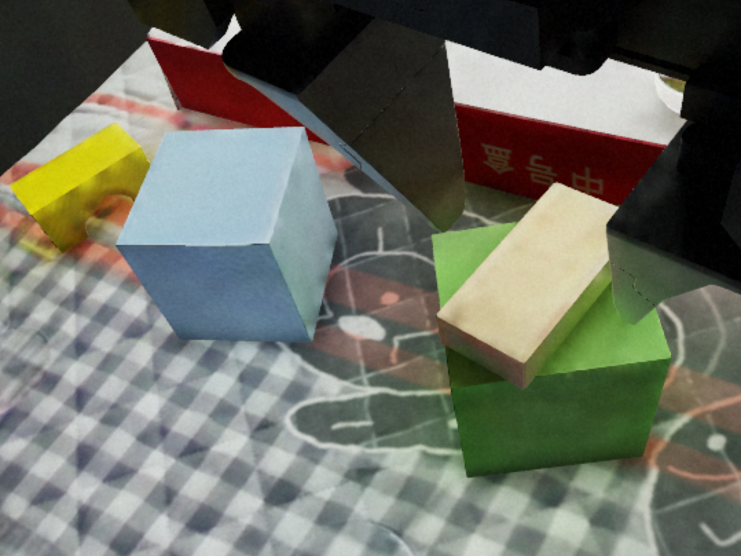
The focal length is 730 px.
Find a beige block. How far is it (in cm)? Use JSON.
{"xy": [521, 286], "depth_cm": 20.2}
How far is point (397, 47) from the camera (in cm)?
16.9
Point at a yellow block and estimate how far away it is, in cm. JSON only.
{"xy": [72, 178], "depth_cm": 33.8}
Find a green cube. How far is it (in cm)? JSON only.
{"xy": [609, 408], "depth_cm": 21.7}
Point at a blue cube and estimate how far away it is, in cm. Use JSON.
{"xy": [238, 212], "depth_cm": 25.9}
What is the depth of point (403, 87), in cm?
17.5
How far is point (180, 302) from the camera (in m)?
0.285
